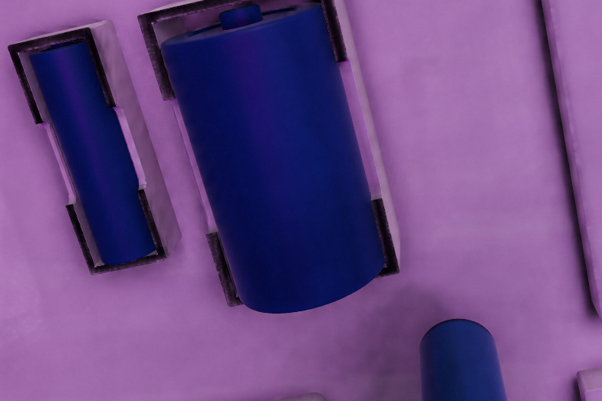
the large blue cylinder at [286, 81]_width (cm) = 3
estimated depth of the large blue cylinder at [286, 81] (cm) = 14
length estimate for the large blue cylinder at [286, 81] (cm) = 6
